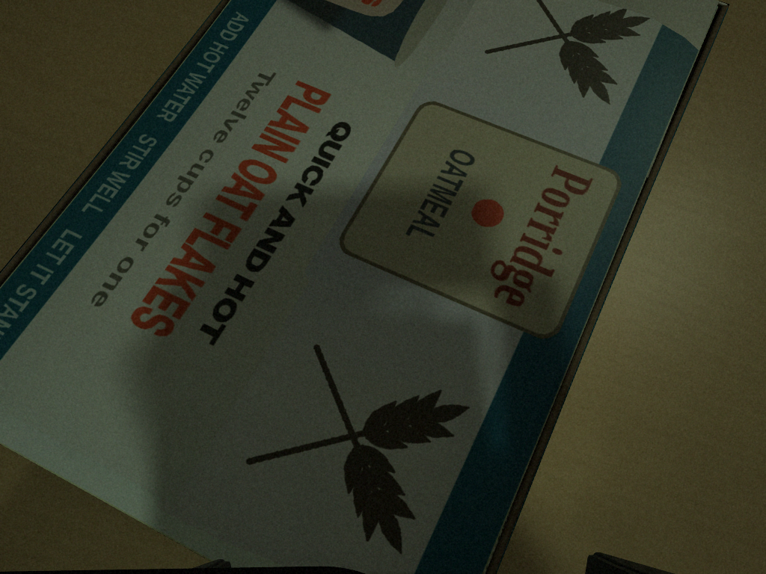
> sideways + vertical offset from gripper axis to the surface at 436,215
Right 1.4 cm / up 1.6 cm
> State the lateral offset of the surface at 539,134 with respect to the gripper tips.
Right 5.6 cm
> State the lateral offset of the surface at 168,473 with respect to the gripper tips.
Left 7.3 cm
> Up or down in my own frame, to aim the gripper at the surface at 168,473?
Down
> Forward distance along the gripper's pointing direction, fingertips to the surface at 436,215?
14.9 cm
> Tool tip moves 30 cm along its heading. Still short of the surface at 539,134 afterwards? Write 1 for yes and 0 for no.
0
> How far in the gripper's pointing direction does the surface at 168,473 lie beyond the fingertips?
6.9 cm
